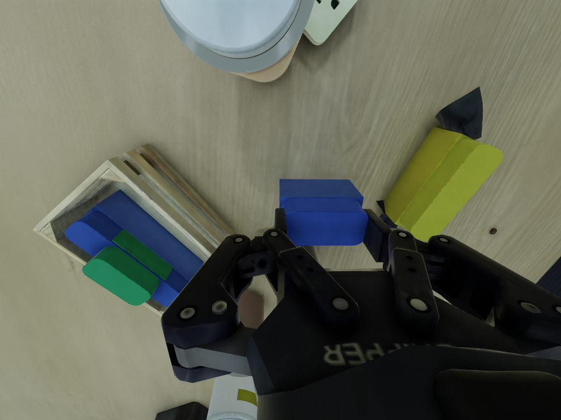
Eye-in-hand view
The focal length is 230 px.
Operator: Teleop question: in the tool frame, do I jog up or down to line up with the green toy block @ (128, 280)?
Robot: down
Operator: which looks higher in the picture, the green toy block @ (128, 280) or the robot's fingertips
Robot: the robot's fingertips
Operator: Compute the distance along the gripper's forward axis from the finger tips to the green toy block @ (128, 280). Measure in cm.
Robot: 0.7
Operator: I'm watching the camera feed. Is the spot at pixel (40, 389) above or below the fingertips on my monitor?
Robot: below
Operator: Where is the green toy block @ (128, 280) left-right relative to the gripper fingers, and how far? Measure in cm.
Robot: 16.6 left
